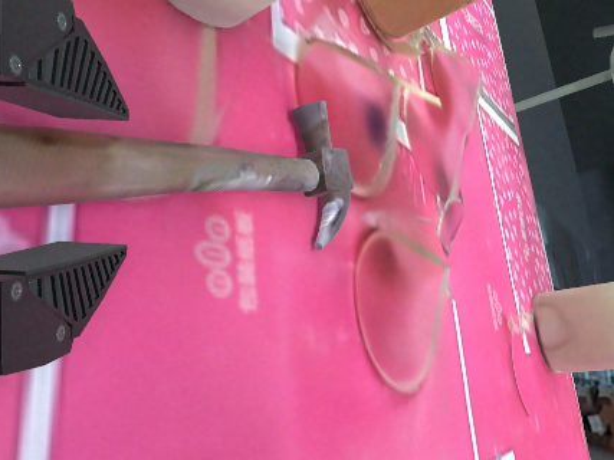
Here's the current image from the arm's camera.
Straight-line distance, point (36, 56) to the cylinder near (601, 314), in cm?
77.1 cm
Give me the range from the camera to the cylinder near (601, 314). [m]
0.711 m
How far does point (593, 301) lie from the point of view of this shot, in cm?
72.8 cm
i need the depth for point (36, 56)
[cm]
13.7 cm
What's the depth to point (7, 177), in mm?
180 mm
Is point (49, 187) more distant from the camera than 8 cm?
yes
